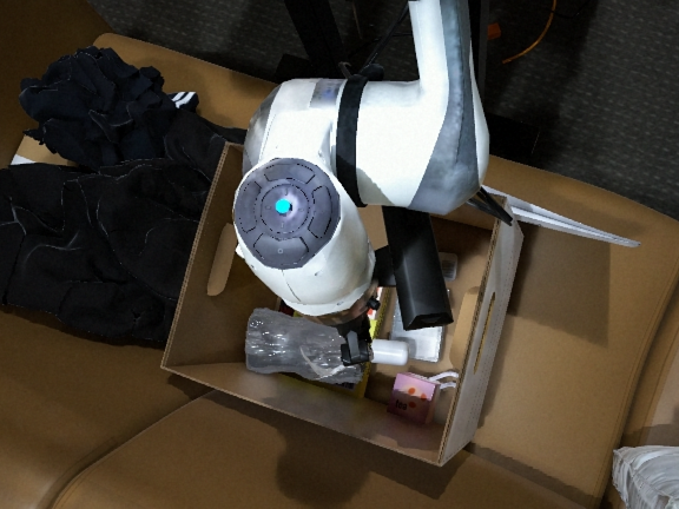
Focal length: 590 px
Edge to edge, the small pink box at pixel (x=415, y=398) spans 7 cm.
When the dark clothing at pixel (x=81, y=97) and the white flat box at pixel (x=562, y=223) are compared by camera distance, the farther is the dark clothing.
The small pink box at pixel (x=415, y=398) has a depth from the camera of 87 cm.
